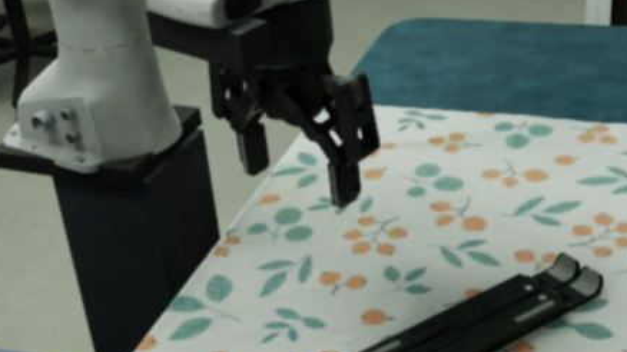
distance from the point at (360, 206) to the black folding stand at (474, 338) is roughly 28.3 centimetres
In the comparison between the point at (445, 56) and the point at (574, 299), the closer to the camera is the point at (574, 299).
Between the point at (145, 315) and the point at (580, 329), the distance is 63.5 centimetres.
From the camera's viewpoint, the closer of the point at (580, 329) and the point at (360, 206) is the point at (580, 329).
